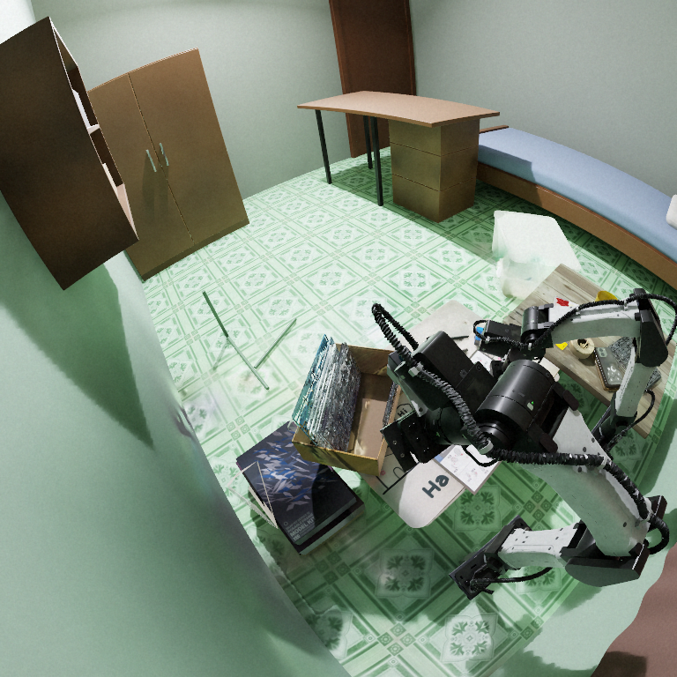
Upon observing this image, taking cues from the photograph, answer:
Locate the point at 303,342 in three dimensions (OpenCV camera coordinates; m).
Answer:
(-0.150, 0.017, 1.428)

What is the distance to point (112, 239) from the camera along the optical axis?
60.8 cm

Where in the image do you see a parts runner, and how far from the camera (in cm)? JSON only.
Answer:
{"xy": [292, 426], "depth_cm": 69.2}

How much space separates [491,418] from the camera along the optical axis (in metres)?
0.249

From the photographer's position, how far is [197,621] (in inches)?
13.21

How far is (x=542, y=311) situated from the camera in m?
0.562

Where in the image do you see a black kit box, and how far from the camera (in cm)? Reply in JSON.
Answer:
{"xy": [285, 477], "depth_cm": 83.3}

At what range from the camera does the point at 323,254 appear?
1841 millimetres

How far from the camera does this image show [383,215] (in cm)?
205.6

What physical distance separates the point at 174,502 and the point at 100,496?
0.277 meters

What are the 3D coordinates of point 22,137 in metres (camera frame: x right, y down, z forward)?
(-0.614, -0.390, 0.346)

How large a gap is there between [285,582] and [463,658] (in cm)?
59.0

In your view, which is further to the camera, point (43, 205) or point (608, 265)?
point (608, 265)

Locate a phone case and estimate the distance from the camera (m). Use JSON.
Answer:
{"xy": [609, 371], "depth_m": 0.787}

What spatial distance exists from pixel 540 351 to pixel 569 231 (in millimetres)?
1790

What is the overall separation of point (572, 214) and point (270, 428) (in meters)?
1.976

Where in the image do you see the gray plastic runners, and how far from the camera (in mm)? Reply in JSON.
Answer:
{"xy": [344, 359], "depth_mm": 827}

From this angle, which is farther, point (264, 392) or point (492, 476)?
point (264, 392)

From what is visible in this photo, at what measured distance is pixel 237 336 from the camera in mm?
1507

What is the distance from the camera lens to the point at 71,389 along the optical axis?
1.456ft
